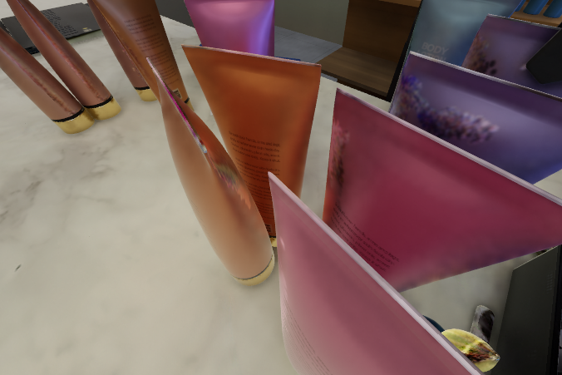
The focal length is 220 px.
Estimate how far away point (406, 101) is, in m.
0.11
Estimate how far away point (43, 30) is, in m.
0.28
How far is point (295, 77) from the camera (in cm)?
10.3
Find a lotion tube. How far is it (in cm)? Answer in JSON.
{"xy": [52, 52], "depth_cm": 30.2}
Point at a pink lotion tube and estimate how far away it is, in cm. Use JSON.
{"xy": [414, 174], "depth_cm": 6.9}
